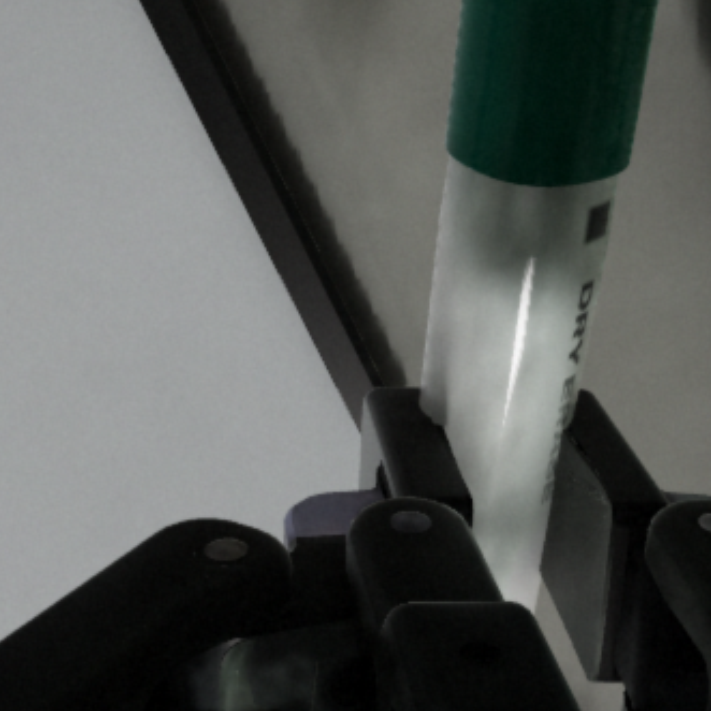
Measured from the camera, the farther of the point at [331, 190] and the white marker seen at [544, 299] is the point at [331, 190].
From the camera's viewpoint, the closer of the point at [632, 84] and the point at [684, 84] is the point at [632, 84].
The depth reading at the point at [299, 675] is twelve centimetres.
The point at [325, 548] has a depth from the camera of thirteen centimetres.
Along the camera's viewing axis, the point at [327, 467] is thirty-two centimetres out.
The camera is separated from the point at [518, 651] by ten centimetres.
